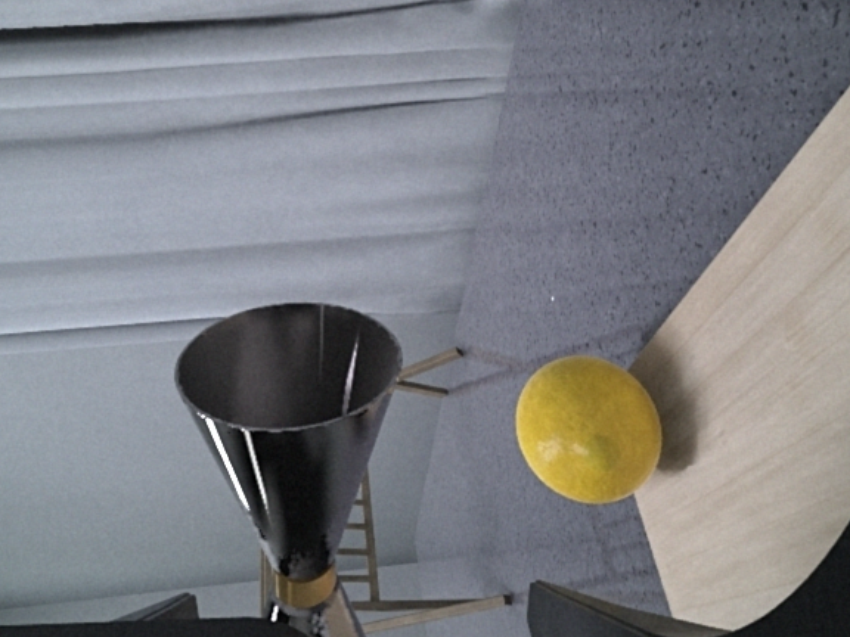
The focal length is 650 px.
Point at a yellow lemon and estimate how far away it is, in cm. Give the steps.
Position in the image: (616, 432)
Edges: (588, 356), (588, 502)
Span in pixels = 502 - 356 = 146 px
True span ≈ 6.4 cm
Depth = focal length * true span / span in pixels = 650 * 6.4 / 146 = 28.5 cm
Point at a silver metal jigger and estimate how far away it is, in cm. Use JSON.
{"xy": [279, 419], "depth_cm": 13.2}
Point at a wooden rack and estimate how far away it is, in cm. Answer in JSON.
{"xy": [459, 609], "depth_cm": 73.0}
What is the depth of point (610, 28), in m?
0.37
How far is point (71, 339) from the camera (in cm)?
88.3
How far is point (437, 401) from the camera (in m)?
1.48
